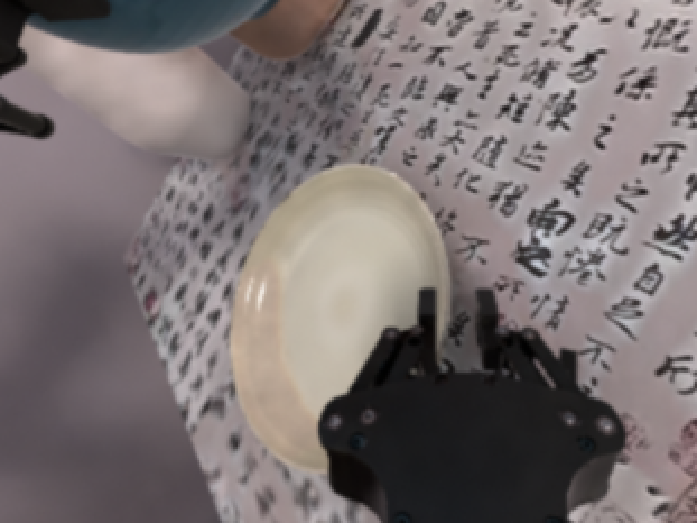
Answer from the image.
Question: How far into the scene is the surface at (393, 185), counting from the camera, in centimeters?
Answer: I'd say 26.1 centimeters.

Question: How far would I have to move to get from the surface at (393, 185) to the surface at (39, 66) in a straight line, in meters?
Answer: Looks like 0.312 meters.

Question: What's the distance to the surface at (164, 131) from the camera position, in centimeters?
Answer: Its depth is about 40.5 centimeters.

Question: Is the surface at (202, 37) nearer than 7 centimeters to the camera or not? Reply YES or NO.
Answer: NO

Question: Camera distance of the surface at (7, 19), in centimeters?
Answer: Looks like 12.7 centimeters.

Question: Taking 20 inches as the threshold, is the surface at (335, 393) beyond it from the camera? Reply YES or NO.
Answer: NO

